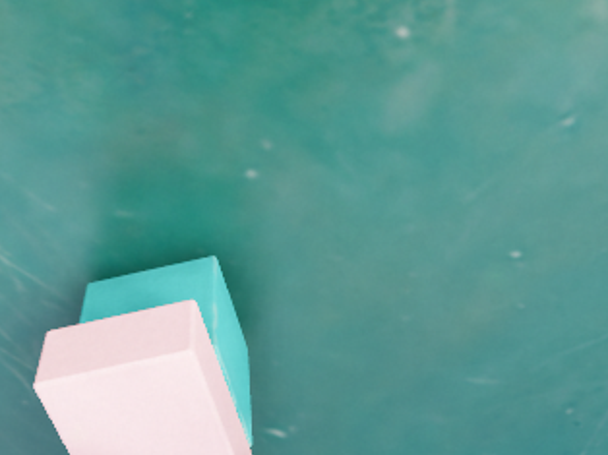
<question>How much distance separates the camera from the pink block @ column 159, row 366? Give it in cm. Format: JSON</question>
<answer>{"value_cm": 14.4}</answer>
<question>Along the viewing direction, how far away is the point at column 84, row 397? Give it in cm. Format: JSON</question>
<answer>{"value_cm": 14.6}</answer>
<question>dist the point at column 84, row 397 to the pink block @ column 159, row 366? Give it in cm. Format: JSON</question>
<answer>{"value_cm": 1.5}</answer>
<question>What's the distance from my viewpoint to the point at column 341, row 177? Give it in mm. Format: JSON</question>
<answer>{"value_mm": 177}</answer>
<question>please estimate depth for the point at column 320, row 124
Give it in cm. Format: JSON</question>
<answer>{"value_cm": 16.9}</answer>
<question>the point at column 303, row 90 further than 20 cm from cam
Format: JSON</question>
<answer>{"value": false}</answer>
